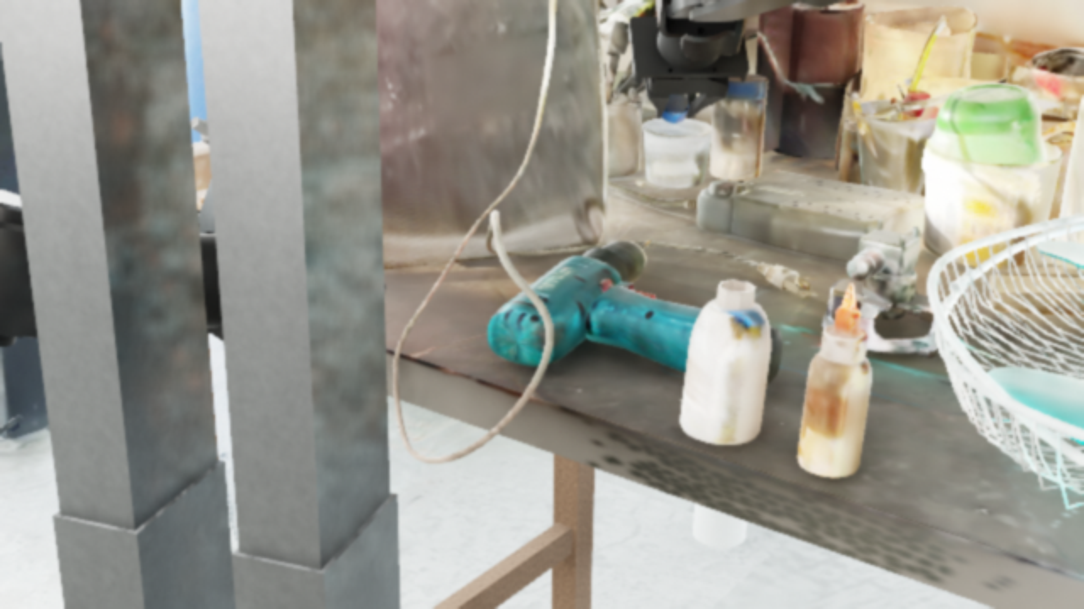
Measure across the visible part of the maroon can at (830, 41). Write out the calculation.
True size ~ 7.1 cm
Edge pixels: (791, 38), (860, 44)
Size in the image = sqrt((860 - 791)**2 + (44 - 38)**2) = 69 px
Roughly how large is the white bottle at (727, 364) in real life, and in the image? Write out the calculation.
True size ~ 9.9 cm
Edge pixels: (717, 444), (738, 281)
Size in the image = sqrt((738 - 717)**2 + (444 - 281)**2) = 164 px
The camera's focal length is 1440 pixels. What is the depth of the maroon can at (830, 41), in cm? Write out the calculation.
Depth = focal length * true size / size in the image = 1440 * 7.1 / 69 = 148.2 cm
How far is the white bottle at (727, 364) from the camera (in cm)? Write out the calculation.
Depth = focal length * true size / size in the image = 1440 * 9.9 / 164 = 86.9 cm
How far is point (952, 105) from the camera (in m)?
1.152
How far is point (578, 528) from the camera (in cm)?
190.6
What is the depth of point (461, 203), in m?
1.146
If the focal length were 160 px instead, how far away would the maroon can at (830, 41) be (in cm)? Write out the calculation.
Depth = focal length * true size / size in the image = 160 * 7.1 / 69 = 16.5 cm
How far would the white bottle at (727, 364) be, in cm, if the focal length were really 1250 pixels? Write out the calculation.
Depth = focal length * true size / size in the image = 1250 * 9.9 / 164 = 75.5 cm
